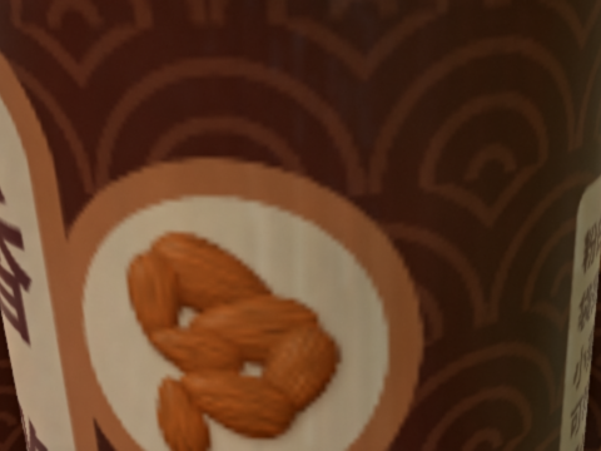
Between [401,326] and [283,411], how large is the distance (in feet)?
0.038

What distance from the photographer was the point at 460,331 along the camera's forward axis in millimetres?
66

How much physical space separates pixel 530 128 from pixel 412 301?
0.054 ft

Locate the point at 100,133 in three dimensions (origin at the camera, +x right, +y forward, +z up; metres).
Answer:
(-0.015, 0.060, 0.007)

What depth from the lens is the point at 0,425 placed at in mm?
114

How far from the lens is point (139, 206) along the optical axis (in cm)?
6.1

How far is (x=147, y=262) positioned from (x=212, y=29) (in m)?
0.019

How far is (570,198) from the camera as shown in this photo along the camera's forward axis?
0.070 metres

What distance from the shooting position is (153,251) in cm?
6.2

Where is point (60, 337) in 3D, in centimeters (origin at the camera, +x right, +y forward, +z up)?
(-2.1, 7.0, -1.0)

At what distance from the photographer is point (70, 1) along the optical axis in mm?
57

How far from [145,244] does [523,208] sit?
0.099 ft

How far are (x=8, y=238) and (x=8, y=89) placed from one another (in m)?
0.015

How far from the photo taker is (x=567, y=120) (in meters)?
0.066

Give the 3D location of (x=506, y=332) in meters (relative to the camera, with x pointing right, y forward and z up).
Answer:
(0.017, 0.068, -0.009)

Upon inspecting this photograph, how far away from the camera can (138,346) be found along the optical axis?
6.6 centimetres

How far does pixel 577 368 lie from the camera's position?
0.261 ft
